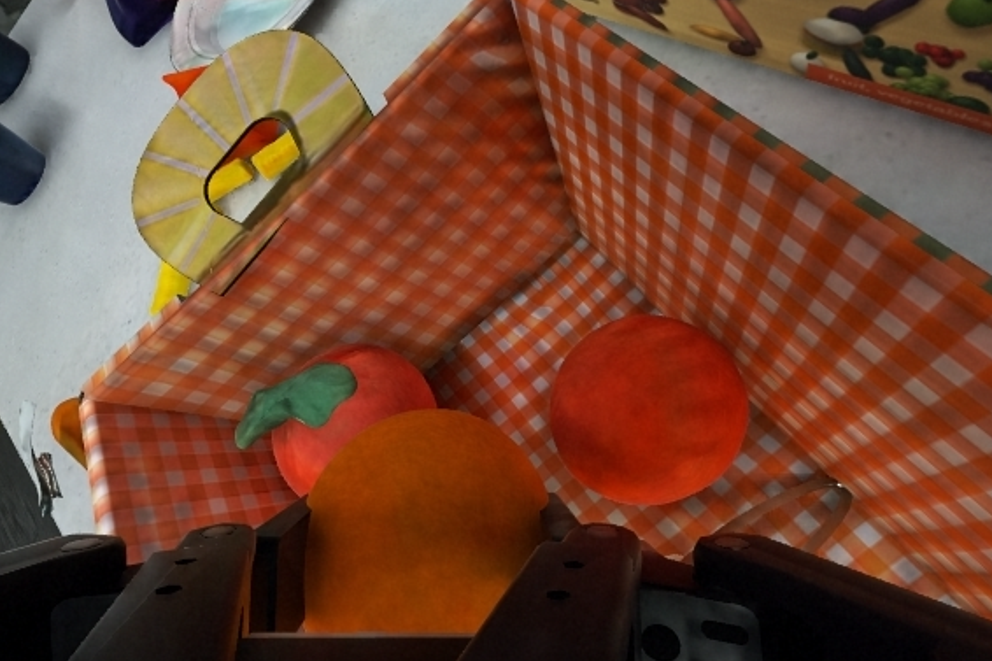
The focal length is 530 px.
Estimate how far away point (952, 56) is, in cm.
15.4
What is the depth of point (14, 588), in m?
0.069
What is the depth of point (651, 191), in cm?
13.9
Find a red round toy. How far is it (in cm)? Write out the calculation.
Pixel: (682, 416)
Edges: (548, 409), (747, 409)
Apparent span = 747 - 548 = 199 px
Physical span ≈ 5.2 cm
Depth = focal length × physical span / apparent span = 530 × 5.2 / 199 = 13.8 cm
